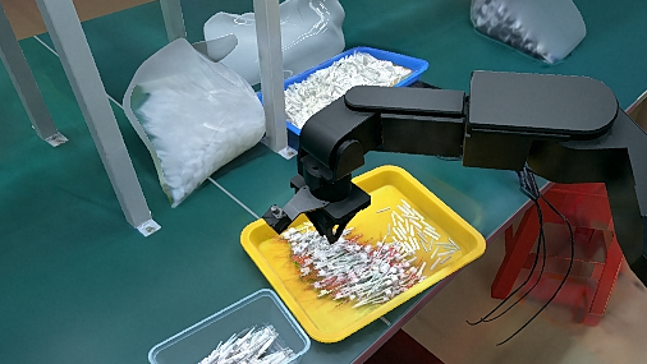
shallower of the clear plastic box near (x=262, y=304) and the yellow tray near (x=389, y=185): the clear plastic box
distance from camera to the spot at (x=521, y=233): 59.2 in
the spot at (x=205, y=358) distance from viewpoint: 28.0 in
